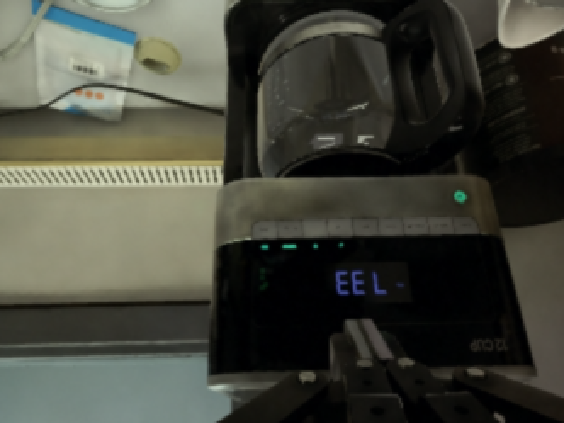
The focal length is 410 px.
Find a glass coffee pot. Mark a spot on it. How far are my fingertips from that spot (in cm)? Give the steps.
Where the fingertips would meet: pixel (357, 343), depth ~ 17.0 cm
Glass coffee pot: pixel (316, 82), depth ~ 32.5 cm
Ahead = object depth - fingertip depth = 32.5 - 17.0 = 15.5 cm
Right of the fingertips ~ -0.3 cm
Down from the fingertips ~ -16.9 cm
Distance = sqrt(ahead**2 + right**2 + down**2) = sqrt(15.5**2 + (-0.3)**2 + (-16.9)**2) = 22.9 cm
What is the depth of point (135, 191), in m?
0.691
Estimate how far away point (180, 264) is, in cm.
63.7
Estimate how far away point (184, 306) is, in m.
0.596
